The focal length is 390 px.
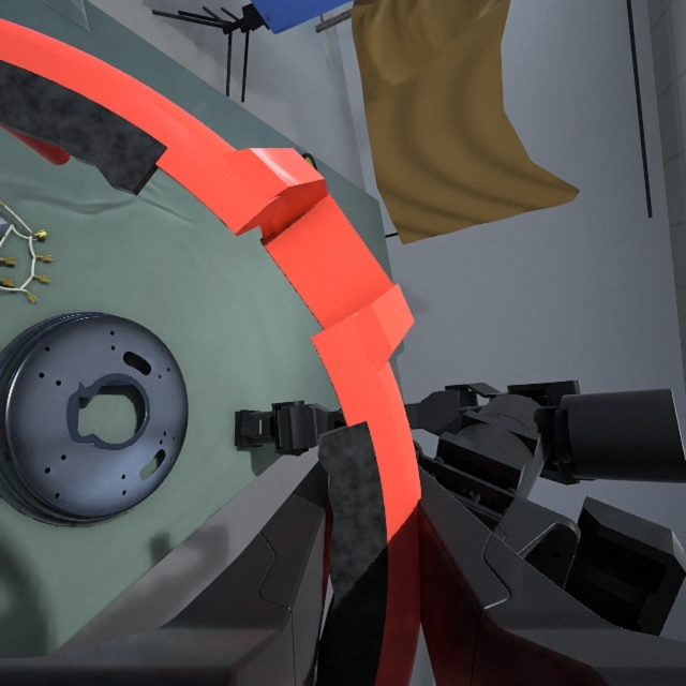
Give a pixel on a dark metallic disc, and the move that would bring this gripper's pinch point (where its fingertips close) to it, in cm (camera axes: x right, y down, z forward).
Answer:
[92,460], offset (-26.9, 8.8, 30.9)

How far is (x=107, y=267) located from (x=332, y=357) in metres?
0.53

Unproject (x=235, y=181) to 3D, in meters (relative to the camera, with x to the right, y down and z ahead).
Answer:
(-0.021, -0.032, 0.078)

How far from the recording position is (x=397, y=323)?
0.09 m

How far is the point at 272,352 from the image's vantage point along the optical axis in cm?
84.1

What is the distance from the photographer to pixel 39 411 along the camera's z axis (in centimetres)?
37.6

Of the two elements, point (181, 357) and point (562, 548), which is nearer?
point (562, 548)

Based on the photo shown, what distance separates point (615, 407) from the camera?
0.24 meters

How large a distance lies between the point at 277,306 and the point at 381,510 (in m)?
0.83

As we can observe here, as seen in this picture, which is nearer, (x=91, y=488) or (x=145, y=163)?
(x=145, y=163)

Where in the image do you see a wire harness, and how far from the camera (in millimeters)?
[44,278], 424 millimeters

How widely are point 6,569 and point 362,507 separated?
1.491 ft

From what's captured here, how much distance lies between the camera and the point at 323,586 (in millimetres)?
83

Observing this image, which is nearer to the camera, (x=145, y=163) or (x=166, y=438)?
(x=145, y=163)

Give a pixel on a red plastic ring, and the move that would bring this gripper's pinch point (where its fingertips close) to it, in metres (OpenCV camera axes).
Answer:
[280, 198], offset (-0.018, -0.067, -0.026)

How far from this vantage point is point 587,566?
0.610 feet

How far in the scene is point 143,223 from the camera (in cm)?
56.4

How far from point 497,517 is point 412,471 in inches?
6.32

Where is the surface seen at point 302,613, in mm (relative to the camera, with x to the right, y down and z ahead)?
(-6, 43, 63)

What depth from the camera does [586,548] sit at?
195 millimetres
